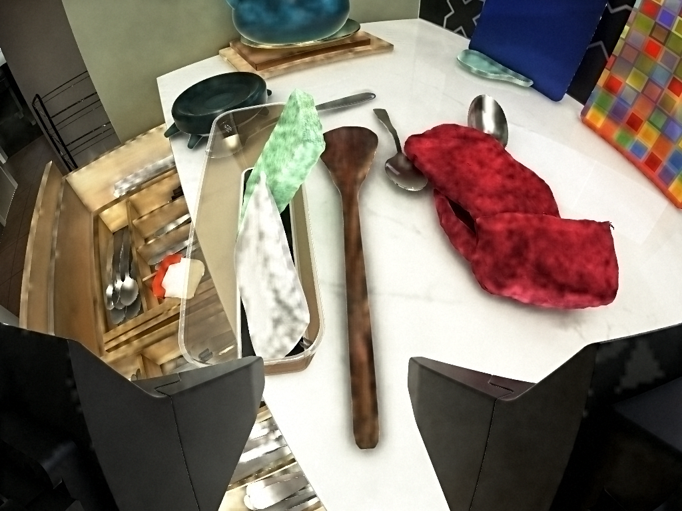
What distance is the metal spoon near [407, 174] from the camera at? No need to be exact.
30 cm.

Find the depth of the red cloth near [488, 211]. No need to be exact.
23 cm.

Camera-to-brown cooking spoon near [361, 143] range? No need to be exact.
32 cm.

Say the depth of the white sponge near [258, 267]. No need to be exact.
17 cm.

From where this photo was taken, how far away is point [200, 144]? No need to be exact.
35 cm.

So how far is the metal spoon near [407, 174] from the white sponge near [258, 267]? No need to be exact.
19 cm.

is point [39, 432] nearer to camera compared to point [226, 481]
Yes.

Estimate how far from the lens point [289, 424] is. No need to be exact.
18 cm.

